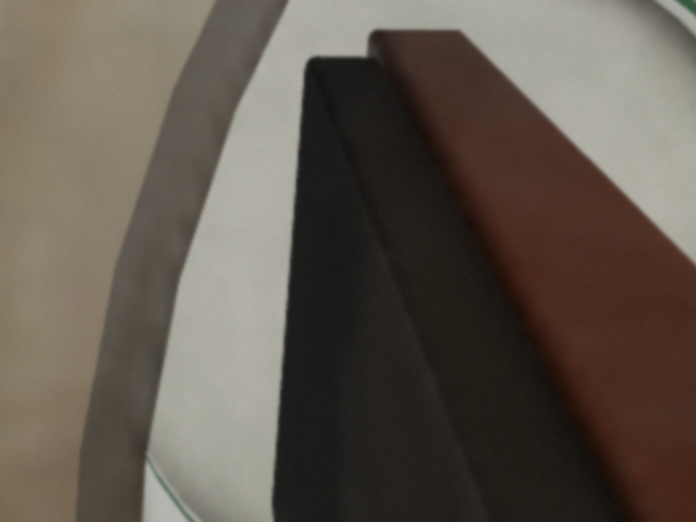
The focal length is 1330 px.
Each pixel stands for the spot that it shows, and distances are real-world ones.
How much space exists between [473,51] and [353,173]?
1.2cm

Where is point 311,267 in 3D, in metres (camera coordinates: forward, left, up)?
(0.058, 0.002, 0.000)

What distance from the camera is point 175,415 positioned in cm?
15.0

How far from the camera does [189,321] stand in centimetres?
15.0

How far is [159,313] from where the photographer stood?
0.039 meters

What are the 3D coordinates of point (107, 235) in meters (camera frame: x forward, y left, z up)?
(0.038, 0.007, 0.001)

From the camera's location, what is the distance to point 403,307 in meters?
0.041

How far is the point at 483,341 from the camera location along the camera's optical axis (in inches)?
1.52

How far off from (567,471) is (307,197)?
0.027 meters

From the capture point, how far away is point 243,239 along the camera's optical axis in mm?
150

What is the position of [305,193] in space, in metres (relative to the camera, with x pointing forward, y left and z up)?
(0.059, 0.002, 0.003)

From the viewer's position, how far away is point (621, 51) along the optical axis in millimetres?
157

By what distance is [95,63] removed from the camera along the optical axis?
0.038m

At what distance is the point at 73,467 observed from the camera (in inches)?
1.52
